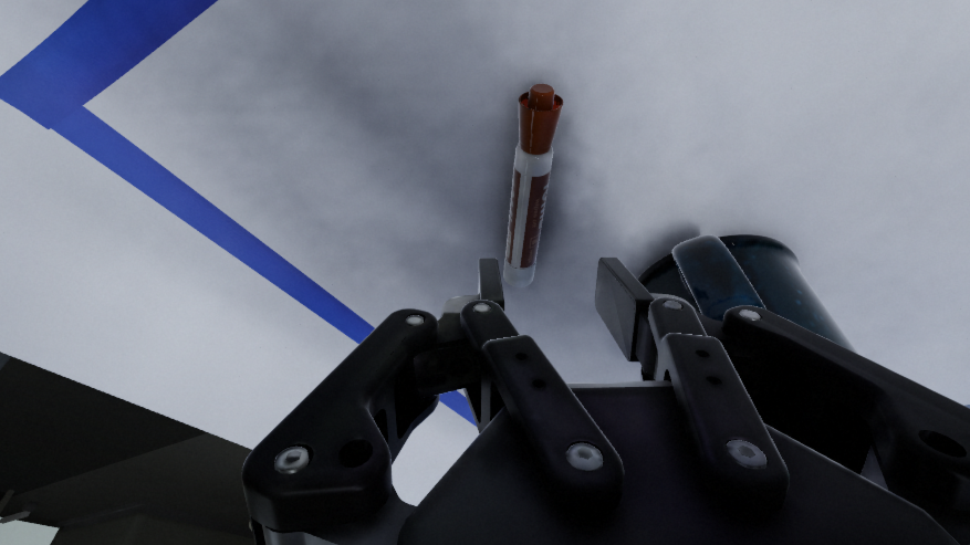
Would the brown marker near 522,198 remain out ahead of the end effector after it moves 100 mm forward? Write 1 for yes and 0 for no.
0
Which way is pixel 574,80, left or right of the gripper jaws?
Right
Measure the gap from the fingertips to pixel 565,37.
About 98 mm
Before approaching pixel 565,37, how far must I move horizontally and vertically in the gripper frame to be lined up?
Right 9 mm, up 92 mm
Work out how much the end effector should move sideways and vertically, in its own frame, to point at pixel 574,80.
Right 16 mm, up 75 mm
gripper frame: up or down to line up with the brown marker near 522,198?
Up
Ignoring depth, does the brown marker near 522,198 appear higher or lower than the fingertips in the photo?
Higher
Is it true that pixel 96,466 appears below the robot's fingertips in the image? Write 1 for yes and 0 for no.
1
